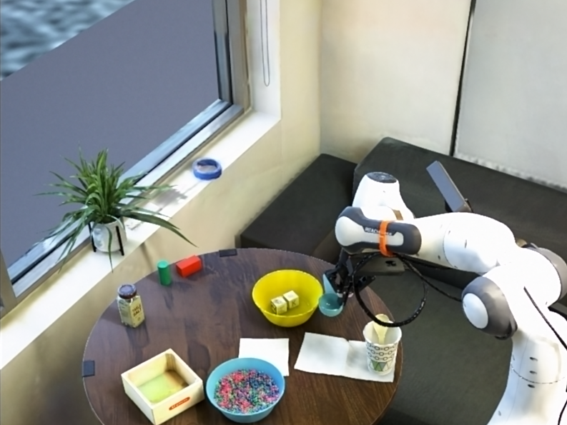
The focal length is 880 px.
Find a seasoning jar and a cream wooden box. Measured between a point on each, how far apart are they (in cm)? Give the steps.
Seasoning jar: pixel (131, 312), depth ≈ 214.2 cm
Cream wooden box: pixel (176, 391), depth ≈ 203.3 cm
Offset across the image ≈ 22.9 cm
Depth offset = 214.2 - 203.3 = 10.9 cm
Total distance = sqrt(offset across the image^2 + depth offset^2) = sqrt(22.9^2 + 10.9^2) = 25.4 cm
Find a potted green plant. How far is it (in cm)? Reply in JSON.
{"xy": [107, 228], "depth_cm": 251.5}
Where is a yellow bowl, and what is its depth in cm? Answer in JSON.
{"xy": [269, 286], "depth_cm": 224.9}
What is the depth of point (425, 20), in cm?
307.8
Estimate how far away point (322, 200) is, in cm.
338.4
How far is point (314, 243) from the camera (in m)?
3.21
